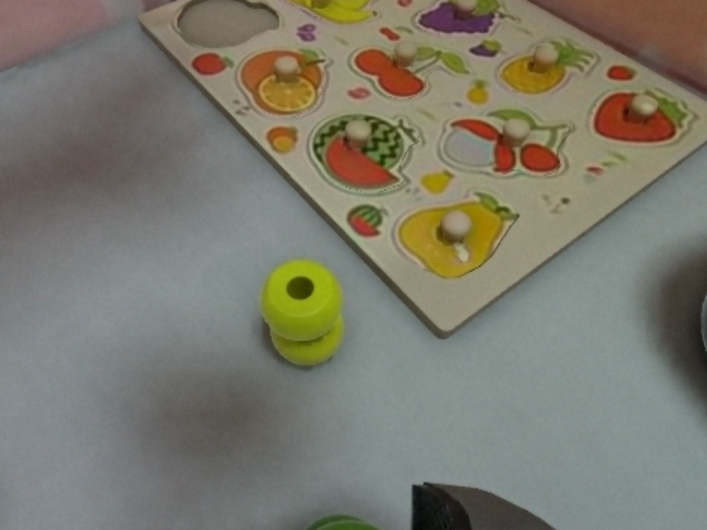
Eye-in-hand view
Prompt: What is the distance between the camera and the wooden fruit puzzle board located at (258, 14), in cm?
Response: 34.9

Prompt: Which is more close to camera, the spot at pixel (581, 258) or the yellow-green bead located at (288, 289)?
Response: yellow-green bead located at (288, 289)

Prompt: How much distance separates the camera from the spot at pixel (204, 368), in cm?
Response: 20.5

